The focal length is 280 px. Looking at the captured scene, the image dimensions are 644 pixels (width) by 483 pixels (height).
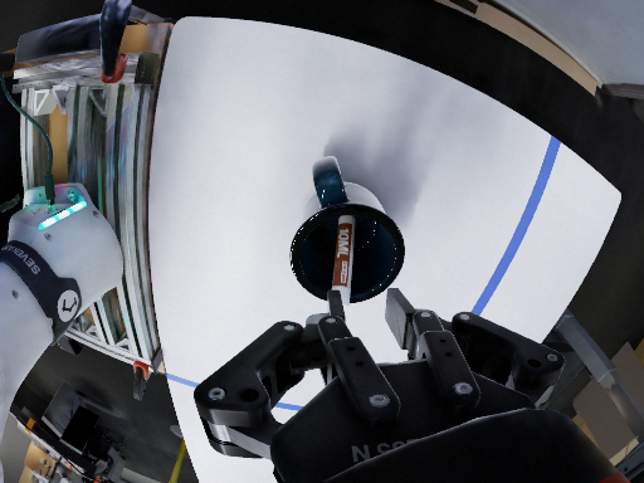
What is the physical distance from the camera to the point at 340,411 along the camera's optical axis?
0.070 meters

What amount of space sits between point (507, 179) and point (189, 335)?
1.756 ft

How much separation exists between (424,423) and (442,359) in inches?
1.00

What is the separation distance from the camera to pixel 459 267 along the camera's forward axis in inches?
14.36

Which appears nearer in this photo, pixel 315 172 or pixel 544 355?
pixel 544 355

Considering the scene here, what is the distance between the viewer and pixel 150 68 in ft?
0.761

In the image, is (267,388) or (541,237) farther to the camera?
(541,237)

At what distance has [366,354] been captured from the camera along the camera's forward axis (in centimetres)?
8.9

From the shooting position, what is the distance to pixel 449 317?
406 millimetres

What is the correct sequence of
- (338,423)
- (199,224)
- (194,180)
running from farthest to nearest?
1. (199,224)
2. (194,180)
3. (338,423)

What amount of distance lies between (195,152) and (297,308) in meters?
0.248

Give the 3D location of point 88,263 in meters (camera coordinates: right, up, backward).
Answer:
(-0.271, -0.026, -0.249)

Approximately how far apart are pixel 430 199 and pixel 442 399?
289mm

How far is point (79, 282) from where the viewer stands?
23.2 centimetres

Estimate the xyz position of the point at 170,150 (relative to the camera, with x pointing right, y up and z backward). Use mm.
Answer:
(-181, 109, -292)

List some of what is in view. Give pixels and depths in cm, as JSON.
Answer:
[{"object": "brown-and-white marker", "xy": [349, 237], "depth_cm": 27.4}]

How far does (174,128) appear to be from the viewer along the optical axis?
0.922 feet

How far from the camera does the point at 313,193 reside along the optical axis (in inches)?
12.56
